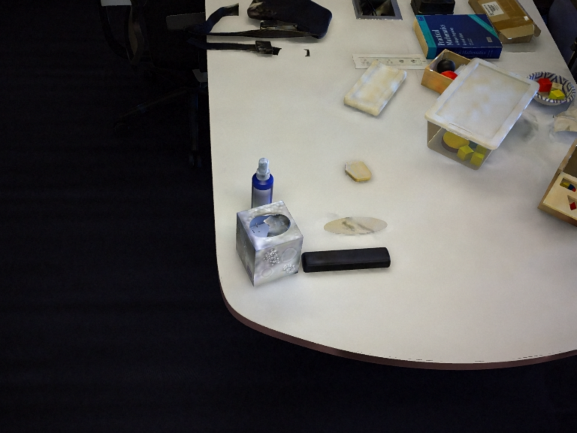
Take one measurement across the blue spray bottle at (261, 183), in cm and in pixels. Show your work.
Real size ≈ 4.9 cm
Edge pixels: (251, 183), (273, 184)
Size in pixels = √((273 - 251)² + (184 - 183)²) = 22 px
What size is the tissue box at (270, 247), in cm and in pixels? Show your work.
Real size ≈ 16.9 cm
Edge pixels: (258, 206), (280, 277)
Size in pixels = √((280 - 258)² + (277 - 206)²) = 74 px
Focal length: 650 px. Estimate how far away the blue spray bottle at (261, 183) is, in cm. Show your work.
Distance = focal length × real size / size in pixels = 650 × 4.9 / 22 = 144.8 cm
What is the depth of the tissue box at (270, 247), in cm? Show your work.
Distance = focal length × real size / size in pixels = 650 × 16.9 / 74 = 148.4 cm
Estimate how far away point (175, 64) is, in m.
2.46
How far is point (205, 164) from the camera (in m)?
2.76
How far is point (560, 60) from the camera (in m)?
2.12
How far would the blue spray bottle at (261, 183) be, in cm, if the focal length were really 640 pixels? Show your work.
Distance = focal length × real size / size in pixels = 640 × 4.9 / 22 = 142.5 cm
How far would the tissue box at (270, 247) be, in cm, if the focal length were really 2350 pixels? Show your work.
Distance = focal length × real size / size in pixels = 2350 × 16.9 / 74 = 536.7 cm
